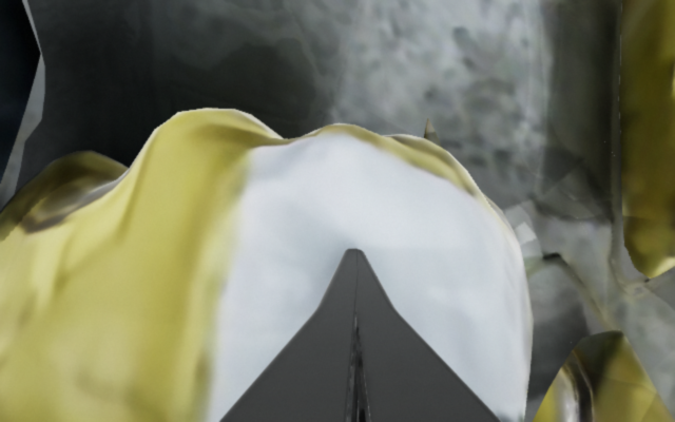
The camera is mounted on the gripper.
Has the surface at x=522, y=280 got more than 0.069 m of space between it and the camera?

Yes

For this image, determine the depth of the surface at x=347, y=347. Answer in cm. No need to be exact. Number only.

7

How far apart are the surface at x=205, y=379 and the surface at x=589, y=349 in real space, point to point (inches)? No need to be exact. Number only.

10

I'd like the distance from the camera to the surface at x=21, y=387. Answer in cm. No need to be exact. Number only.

11

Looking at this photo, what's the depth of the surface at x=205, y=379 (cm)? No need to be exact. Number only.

11

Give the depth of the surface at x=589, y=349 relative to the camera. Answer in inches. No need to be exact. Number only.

11

